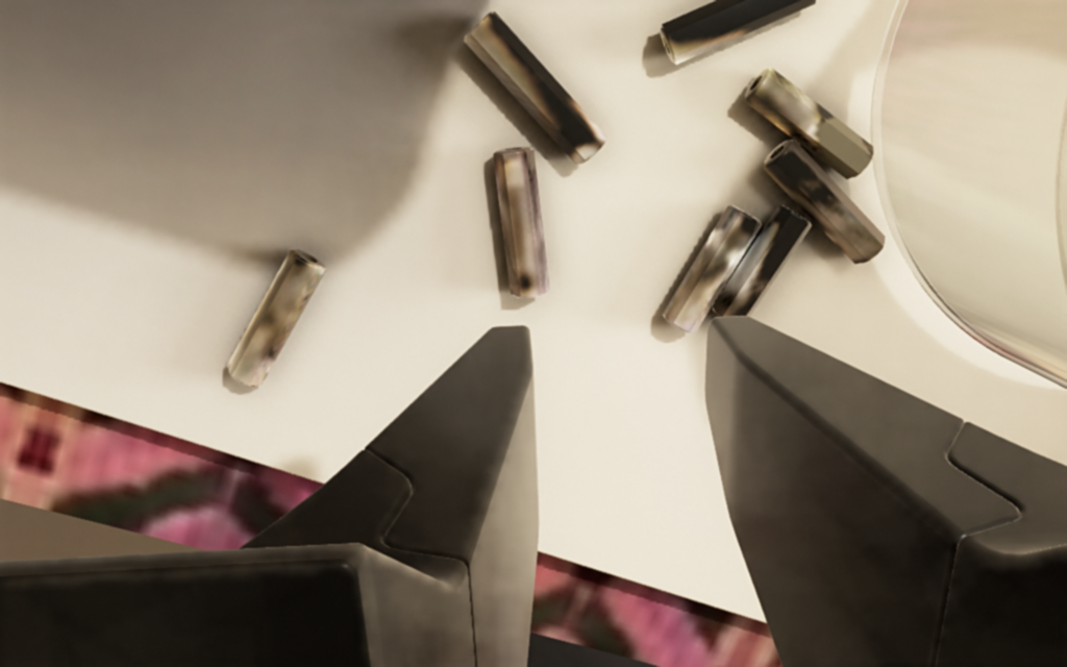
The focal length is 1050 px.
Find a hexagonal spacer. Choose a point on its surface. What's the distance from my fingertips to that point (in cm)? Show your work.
Where the fingertips would meet: at (618, 369), depth ≈ 11.2 cm
Hexagonal spacer: at (522, 163), depth ≈ 16.0 cm
Ahead = object depth − fingertip depth = 16.0 − 11.2 = 4.8 cm
Right of the fingertips ≈ -1.1 cm
Down from the fingertips ≈ -3.0 cm
Straight-line distance = √(ahead² + right² + down²) = √(4.8² + (-1.1)² + (-3.0)²) = 5.8 cm
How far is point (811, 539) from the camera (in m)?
0.083
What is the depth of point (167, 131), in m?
0.163
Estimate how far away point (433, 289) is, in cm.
17.1
